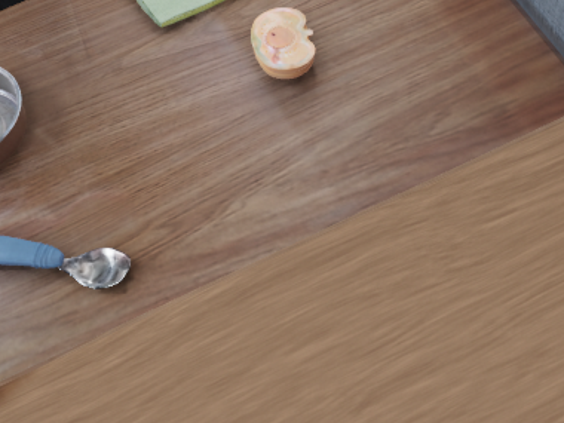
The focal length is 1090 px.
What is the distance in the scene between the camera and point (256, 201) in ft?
2.610

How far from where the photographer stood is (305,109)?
83.4cm

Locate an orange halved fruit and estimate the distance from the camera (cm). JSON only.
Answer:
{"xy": [284, 39], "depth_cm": 83.4}

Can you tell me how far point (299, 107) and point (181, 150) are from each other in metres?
0.095

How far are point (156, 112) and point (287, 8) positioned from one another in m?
0.130

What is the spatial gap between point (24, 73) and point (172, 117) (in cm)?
14.1

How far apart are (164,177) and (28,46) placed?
7.48 inches

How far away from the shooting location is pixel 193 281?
2.515ft

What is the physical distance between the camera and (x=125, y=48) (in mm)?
894

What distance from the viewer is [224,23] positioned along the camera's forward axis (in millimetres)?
894

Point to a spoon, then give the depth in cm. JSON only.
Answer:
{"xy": [110, 272], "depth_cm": 77.8}

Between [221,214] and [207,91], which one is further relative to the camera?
[207,91]

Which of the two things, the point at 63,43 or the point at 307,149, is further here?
the point at 63,43

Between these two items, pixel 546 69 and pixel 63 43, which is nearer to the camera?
pixel 546 69

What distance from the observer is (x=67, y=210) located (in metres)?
0.815

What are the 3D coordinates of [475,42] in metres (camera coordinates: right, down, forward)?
(0.150, -0.131, 0.846)

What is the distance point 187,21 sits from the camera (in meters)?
0.900

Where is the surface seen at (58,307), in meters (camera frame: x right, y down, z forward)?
(-0.157, 0.068, 0.771)

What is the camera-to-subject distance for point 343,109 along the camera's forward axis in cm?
82.9
